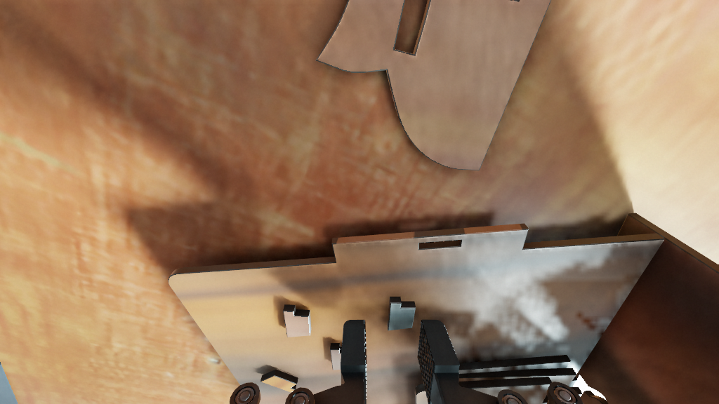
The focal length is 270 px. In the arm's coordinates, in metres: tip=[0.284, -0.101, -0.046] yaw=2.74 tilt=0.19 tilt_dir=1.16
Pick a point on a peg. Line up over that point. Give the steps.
Peg: pixel (302, 325)
Where the gripper would land: (390, 325)
Error right in the picture ~ -0.035 m
Error up in the picture ~ -0.001 m
Picture right, in the arm's axes = (cos(yaw), sin(yaw)) = (cos(2.74), sin(2.74)) = (-0.920, 0.391)
Picture up, in the arm's axes = (-sin(yaw), cos(yaw)) = (-0.391, -0.920)
Move = error right * picture right + error up * picture up = -0.035 * (-0.920, 0.391) + (-0.001) * (-0.391, -0.920) = (0.033, -0.013) m
Goal = tip + move = (0.284, -0.101) + (0.033, -0.013) = (0.317, -0.114) m
Length of the move = sqrt(0.033**2 + (-0.013)**2) = 0.035 m
Lined up before moving (within 0.02 m)? 0.035 >= 0.02, so no
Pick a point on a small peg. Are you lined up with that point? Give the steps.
Small peg: pixel (403, 313)
Where the gripper would land: (390, 325)
Error right in the picture ~ 0.004 m
Error up in the picture ~ 0.007 m
Picture right, in the arm's axes = (cos(yaw), sin(yaw)) = (cos(2.74), sin(2.74)) = (-0.920, 0.391)
Picture up, in the arm's axes = (-sin(yaw), cos(yaw)) = (-0.391, -0.920)
Move = error right * picture right + error up * picture up = 0.004 * (-0.920, 0.391) + 0.007 * (-0.391, -0.920) = (-0.006, -0.005) m
Goal = tip + move = (0.284, -0.101) + (-0.006, -0.005) = (0.278, -0.106) m
Length of the move = sqrt((-0.006)**2 + (-0.005)**2) = 0.008 m
Lined up (within 0.02 m)? 0.008 < 0.02, so yes
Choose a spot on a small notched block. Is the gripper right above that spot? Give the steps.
Small notched block: pixel (279, 377)
Where the gripper would land: (390, 325)
Error right in the picture ~ -0.050 m
Error up in the picture ~ -0.042 m
Picture right, in the arm's axes = (cos(yaw), sin(yaw)) = (cos(2.74), sin(2.74)) = (-0.920, 0.391)
Picture up, in the arm's axes = (-sin(yaw), cos(yaw)) = (-0.391, -0.920)
Move = error right * picture right + error up * picture up = -0.050 * (-0.920, 0.391) + (-0.042) * (-0.391, -0.920) = (0.062, 0.019) m
Goal = tip + move = (0.284, -0.101) + (0.062, 0.019) = (0.346, -0.082) m
Length of the move = sqrt(0.062**2 + 0.019**2) = 0.065 m
Lined up (within 0.02 m)? 0.065 >= 0.02, so no
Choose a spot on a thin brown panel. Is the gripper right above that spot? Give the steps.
Thin brown panel: pixel (556, 376)
Where the gripper would land: (390, 325)
Error right in the picture ~ 0.075 m
Error up in the picture ~ -0.033 m
Picture right, in the arm's axes = (cos(yaw), sin(yaw)) = (cos(2.74), sin(2.74)) = (-0.920, 0.391)
Picture up, in the arm's axes = (-sin(yaw), cos(yaw)) = (-0.391, -0.920)
Move = error right * picture right + error up * picture up = 0.075 * (-0.920, 0.391) + (-0.033) * (-0.391, -0.920) = (-0.056, 0.060) m
Goal = tip + move = (0.284, -0.101) + (-0.056, 0.060) = (0.228, -0.041) m
Length of the move = sqrt((-0.056)**2 + 0.060**2) = 0.082 m
Lined up (within 0.02 m)? 0.082 >= 0.02, so no
